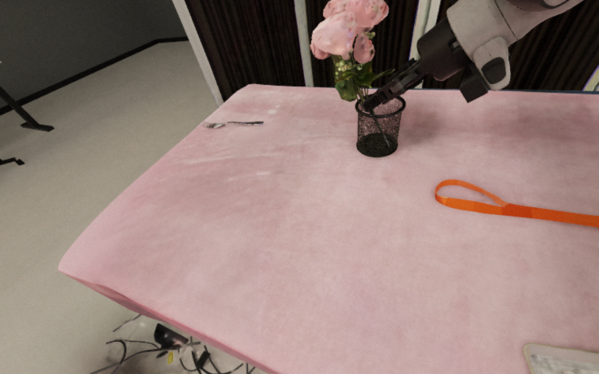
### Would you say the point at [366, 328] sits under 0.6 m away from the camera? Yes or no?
Yes

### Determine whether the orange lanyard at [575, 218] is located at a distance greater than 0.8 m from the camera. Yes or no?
No

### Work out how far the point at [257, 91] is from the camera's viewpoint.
About 0.82 m

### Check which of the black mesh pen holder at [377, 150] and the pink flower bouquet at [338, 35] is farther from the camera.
The black mesh pen holder

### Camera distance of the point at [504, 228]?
About 0.35 m

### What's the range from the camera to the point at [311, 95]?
About 0.73 m

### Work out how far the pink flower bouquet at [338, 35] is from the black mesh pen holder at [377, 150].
About 0.24 m

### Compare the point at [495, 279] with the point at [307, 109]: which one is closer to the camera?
The point at [495, 279]

